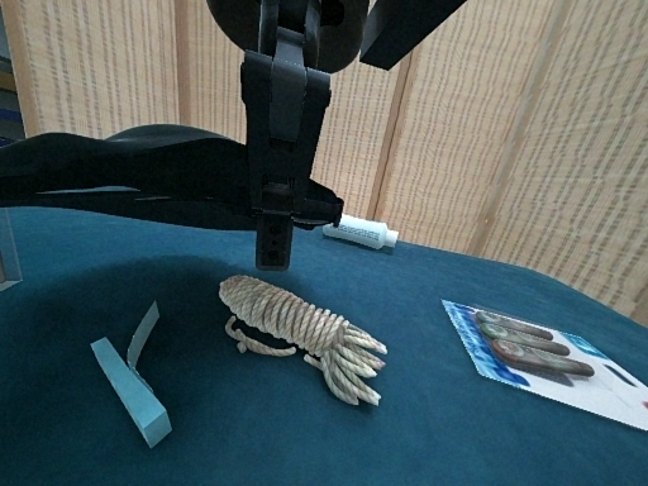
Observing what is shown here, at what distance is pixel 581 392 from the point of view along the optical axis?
6.81 inches

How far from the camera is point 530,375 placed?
0.600ft

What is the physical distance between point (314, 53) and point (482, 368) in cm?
26.0

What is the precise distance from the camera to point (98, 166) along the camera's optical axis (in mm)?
144

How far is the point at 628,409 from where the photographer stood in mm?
165

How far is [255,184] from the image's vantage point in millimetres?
84

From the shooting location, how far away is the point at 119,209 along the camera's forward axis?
0.707ft

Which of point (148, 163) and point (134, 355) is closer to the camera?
point (134, 355)

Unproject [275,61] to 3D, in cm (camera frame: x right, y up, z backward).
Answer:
(-1.4, 5.1, -5.6)

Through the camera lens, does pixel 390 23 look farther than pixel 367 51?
No

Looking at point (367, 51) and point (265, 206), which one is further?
point (367, 51)

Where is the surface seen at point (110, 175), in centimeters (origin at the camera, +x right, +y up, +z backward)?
(-16.9, 5.4, -15.7)

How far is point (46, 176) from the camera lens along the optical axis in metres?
0.119

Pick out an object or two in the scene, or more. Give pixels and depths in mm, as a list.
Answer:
- white bottle (376,230): 450 mm
- black cap (209,185): 217 mm

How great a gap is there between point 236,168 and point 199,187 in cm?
5.6

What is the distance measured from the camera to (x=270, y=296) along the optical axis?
178mm

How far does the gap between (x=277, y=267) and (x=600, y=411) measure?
27.9cm

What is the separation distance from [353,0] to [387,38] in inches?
2.28
